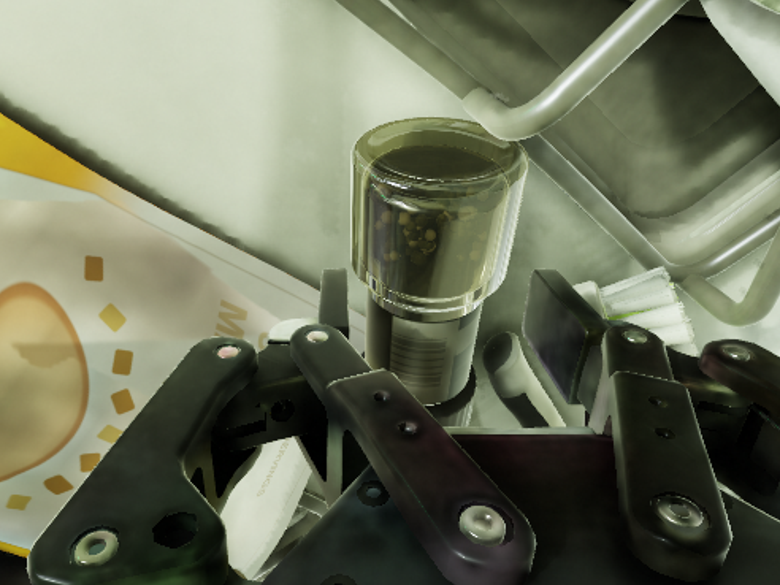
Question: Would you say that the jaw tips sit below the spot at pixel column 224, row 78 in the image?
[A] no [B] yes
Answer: [B] yes

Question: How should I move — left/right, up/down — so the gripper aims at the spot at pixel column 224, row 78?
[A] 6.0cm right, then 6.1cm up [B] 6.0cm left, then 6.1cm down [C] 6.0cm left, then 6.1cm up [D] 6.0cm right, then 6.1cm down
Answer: [C] 6.0cm left, then 6.1cm up

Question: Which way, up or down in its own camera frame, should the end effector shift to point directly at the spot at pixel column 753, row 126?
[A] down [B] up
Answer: [B] up

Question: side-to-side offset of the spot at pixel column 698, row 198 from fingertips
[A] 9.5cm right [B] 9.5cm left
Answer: [A] 9.5cm right

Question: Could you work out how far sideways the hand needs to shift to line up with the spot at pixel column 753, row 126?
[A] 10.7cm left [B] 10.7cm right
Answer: [B] 10.7cm right

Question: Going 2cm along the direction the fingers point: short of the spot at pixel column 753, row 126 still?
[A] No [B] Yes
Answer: [B] Yes

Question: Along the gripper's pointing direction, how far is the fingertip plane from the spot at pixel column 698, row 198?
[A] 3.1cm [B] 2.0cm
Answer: [A] 3.1cm

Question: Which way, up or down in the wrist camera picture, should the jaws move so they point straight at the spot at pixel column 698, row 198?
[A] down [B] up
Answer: [B] up

